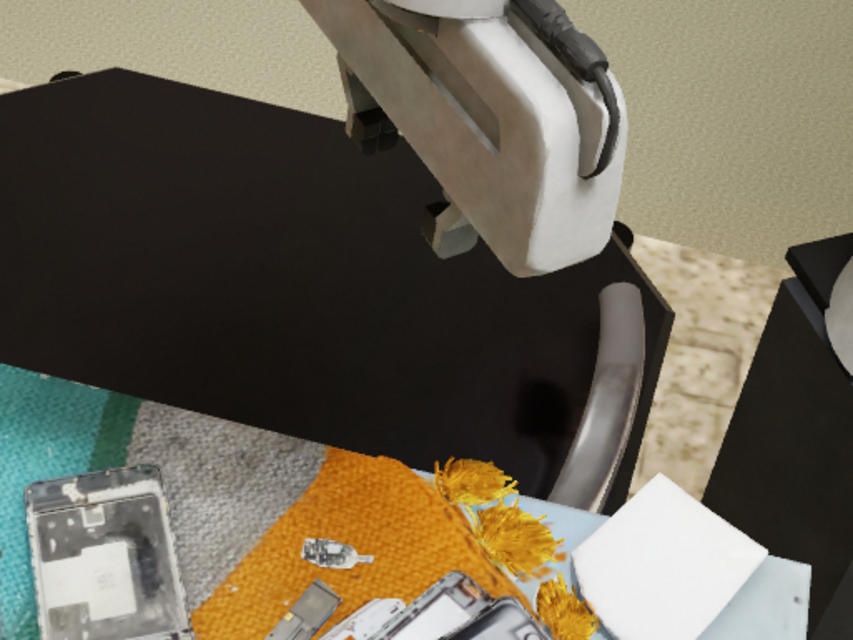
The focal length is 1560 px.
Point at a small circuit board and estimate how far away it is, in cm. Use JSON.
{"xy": [321, 554], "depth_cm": 80.7}
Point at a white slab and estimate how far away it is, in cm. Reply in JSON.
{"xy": [684, 544], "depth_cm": 81.2}
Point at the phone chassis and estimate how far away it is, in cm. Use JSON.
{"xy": [85, 539], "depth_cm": 80.9}
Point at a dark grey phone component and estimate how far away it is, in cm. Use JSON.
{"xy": [293, 637], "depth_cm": 77.3}
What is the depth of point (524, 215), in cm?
52.0
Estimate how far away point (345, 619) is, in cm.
78.3
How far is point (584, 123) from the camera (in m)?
0.496
